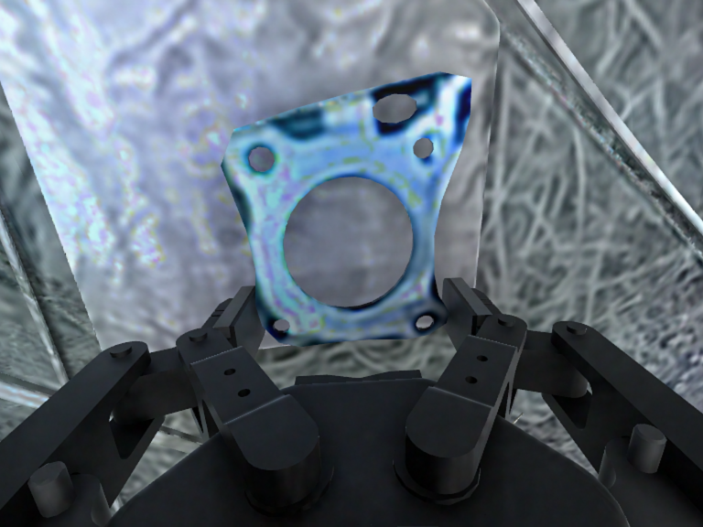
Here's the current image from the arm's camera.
* **depth of the metal gasket near (297,141):** 0.120 meters
* **d(the metal gasket near (297,141), the spot at (654,435)):** 0.119 meters
* **the spot at (231,146) vs the spot at (588,120) nearer:** the spot at (231,146)
* **sensor-to-spot at (162,226) distance:** 0.161 meters
* **foreground pick, the spot at (509,360) vs the spot at (357,285):** the spot at (509,360)
* **the spot at (654,435) depth value:** 0.063 meters
